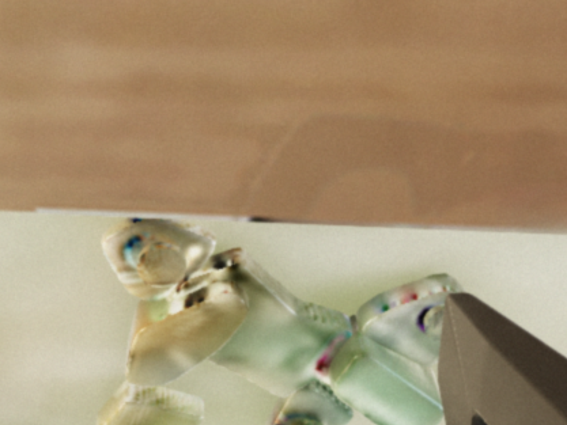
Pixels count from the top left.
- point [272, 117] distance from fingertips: 30 mm
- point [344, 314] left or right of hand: Right
